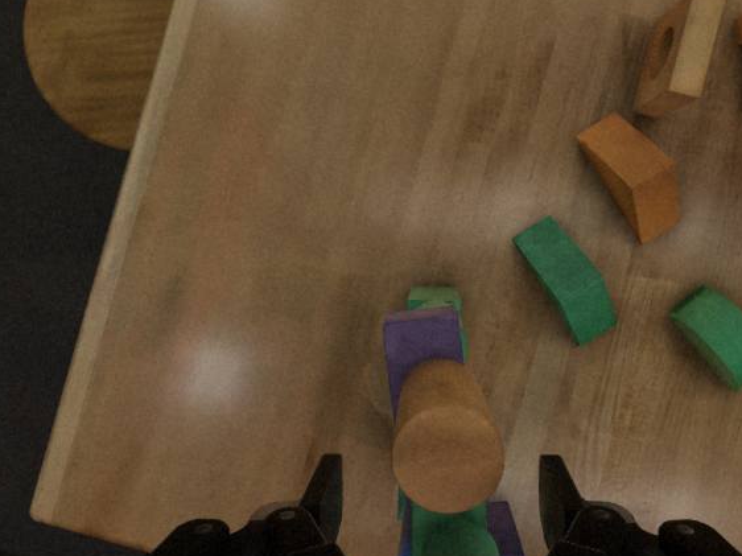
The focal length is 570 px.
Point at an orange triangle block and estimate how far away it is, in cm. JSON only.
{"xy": [605, 141], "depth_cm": 44.4}
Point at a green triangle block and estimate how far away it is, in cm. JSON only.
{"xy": [553, 252], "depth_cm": 43.6}
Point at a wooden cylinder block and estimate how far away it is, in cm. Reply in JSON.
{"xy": [470, 462], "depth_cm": 19.9}
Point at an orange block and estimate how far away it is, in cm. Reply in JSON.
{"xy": [685, 69], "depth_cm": 38.6}
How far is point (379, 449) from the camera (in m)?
0.463
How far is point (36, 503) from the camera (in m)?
0.464
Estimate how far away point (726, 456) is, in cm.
46.2
